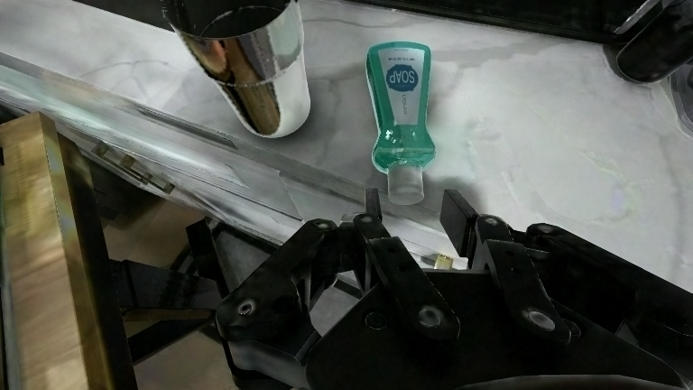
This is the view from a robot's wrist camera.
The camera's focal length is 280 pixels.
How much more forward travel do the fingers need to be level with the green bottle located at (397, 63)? About 0.081 meters
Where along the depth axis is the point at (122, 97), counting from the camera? About 0.247 meters
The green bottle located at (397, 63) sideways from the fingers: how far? Left by 0.001 meters
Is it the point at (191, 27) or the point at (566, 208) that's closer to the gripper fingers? The point at (566, 208)
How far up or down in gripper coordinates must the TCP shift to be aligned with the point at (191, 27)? Up by 0.097 meters
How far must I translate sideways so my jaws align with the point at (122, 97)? Left by 0.237 meters
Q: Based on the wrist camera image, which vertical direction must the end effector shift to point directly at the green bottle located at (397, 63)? Up
